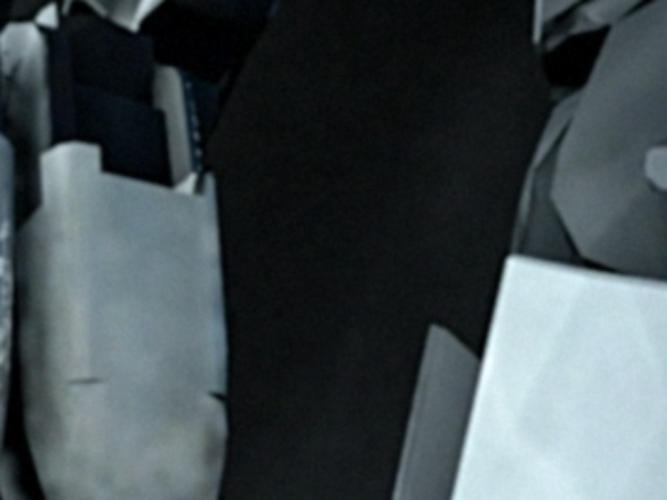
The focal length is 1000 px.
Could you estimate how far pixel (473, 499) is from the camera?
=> 2.6 inches
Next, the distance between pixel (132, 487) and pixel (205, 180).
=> 1.1 inches
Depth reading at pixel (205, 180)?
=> 3.4 inches
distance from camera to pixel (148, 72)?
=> 3.9 inches
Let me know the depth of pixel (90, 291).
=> 3.0 inches
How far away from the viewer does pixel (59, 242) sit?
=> 3.0 inches
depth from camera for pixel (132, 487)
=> 2.8 inches
